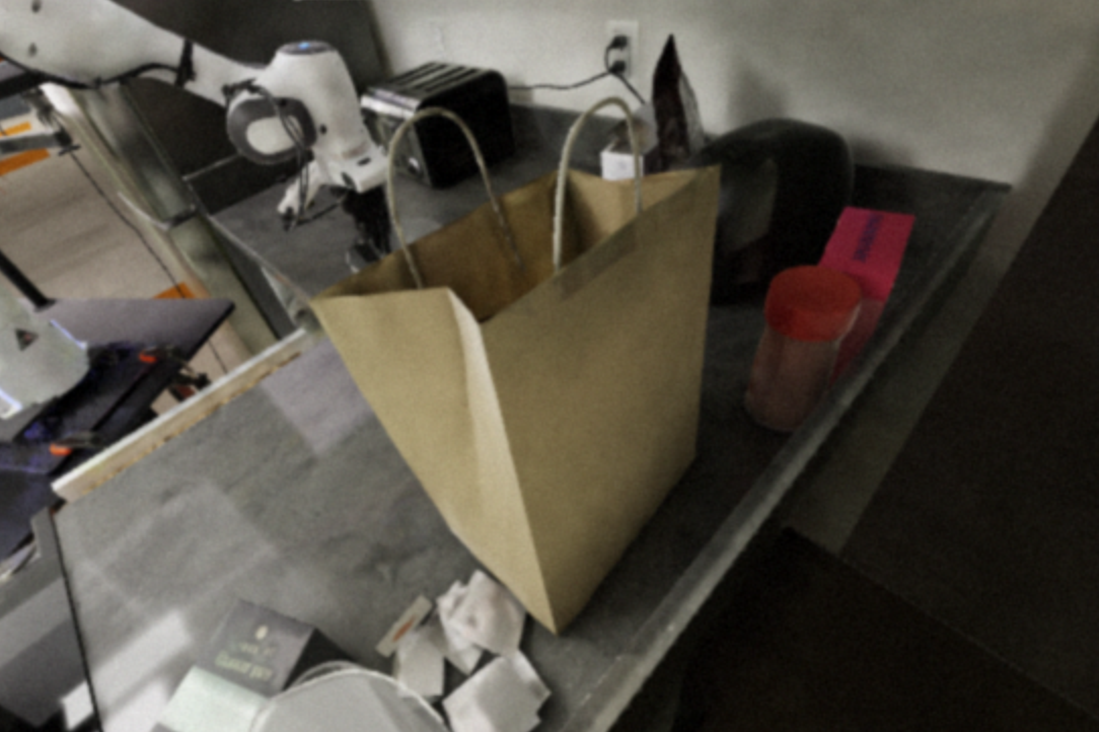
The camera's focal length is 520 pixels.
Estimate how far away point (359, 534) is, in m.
0.572
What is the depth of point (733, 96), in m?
0.833
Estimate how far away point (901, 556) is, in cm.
124.1
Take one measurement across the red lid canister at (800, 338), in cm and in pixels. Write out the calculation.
Actual span: about 18.1 cm
Opposite edges: (770, 429), (824, 268)
Span in pixels = sqrt((824 - 770)^2 + (429 - 268)^2) = 170 px
